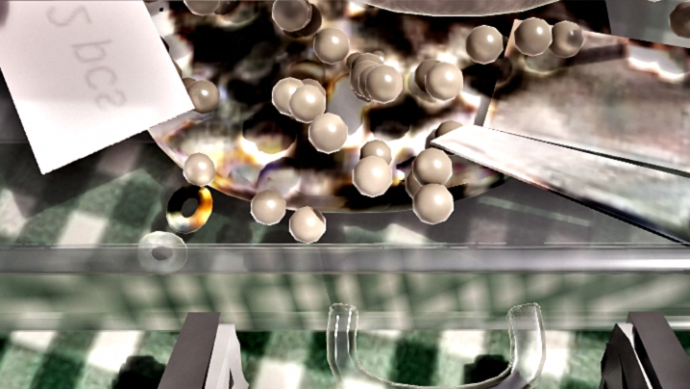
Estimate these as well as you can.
Estimate how far pixel column 670, row 48 sits to the left or right of the gripper tips. In cm, please.
Right by 4.4 cm.
Estimate how far pixel column 464, row 76 sits to the left or right of the gripper tips. In cm, please.
Right by 0.9 cm.
Estimate how far pixel column 473, row 353 sits to the left or right of the gripper tips. In cm, please.
Right by 1.1 cm.
how far in front of the tool tip is pixel column 464, row 76, along the approach
In cm, please.
4.3 cm.
Along the approach direction, how far must the gripper still advance to reach pixel column 670, row 48? In cm, please.
4.3 cm.
